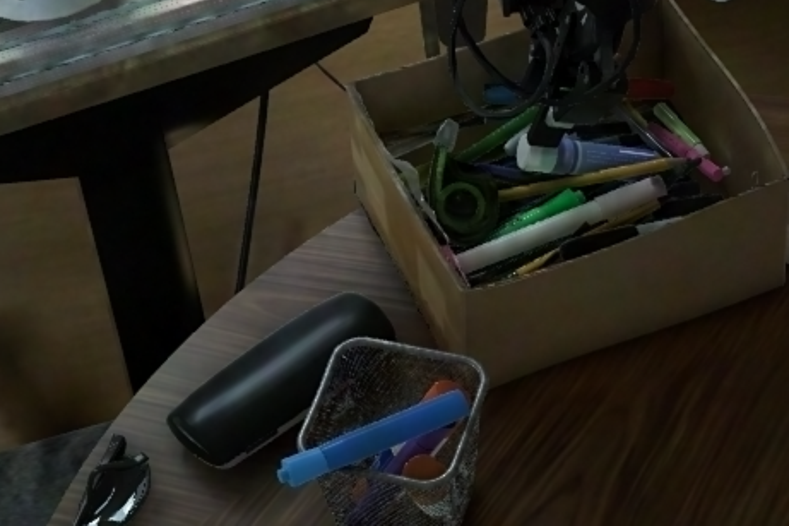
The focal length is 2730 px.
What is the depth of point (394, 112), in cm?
184.8
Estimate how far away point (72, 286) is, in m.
3.150
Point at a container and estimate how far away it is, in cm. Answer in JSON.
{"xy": [469, 441], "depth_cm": 164.4}
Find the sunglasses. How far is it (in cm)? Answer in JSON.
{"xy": [127, 492], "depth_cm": 173.8}
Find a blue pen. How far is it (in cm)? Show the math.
Pixel: (363, 449)
Edges: (325, 458), (466, 401)
Span in pixels = sqrt((466 - 325)**2 + (458 - 401)**2) = 152 px
Real span ~ 9.2 cm
Distance = focal length * real span / span in pixels = 2730 * 9.2 / 152 = 165.2 cm
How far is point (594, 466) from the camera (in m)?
1.722
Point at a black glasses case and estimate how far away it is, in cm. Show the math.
Pixel: (290, 353)
Edges: (186, 447), (381, 308)
Span in pixels = sqrt((381 - 186)**2 + (447 - 308)**2) = 239 px
Real span ~ 15.9 cm
Distance = focal length * real span / span in pixels = 2730 * 15.9 / 239 = 181.6 cm
